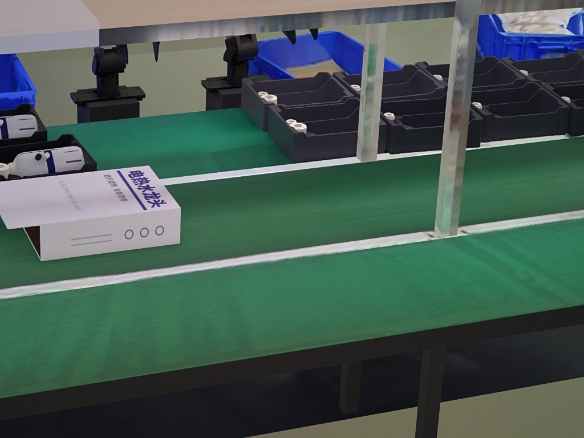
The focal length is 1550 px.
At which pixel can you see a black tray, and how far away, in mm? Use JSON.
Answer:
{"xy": [337, 133], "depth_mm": 3921}

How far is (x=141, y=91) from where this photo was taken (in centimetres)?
429.6

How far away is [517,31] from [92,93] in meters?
1.481

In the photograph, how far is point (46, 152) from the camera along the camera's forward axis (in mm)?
3671

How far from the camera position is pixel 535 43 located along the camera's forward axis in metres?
4.922

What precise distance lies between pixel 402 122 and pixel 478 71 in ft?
1.557

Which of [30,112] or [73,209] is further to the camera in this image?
[30,112]

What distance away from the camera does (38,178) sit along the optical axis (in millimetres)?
3535

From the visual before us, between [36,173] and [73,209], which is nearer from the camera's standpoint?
[73,209]

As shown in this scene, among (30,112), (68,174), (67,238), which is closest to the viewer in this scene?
(67,238)

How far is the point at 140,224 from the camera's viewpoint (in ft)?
11.178

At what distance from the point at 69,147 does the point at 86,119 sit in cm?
55.7

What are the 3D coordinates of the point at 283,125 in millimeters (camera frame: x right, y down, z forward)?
(-21, -239, 3937)

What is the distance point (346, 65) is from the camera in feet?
15.772

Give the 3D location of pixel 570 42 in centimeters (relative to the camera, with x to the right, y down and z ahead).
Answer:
(88.7, -56.2, 493.0)

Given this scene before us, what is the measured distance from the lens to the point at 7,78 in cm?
440.6

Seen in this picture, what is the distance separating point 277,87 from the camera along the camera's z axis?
13.977 ft

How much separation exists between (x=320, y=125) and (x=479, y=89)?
0.511 meters
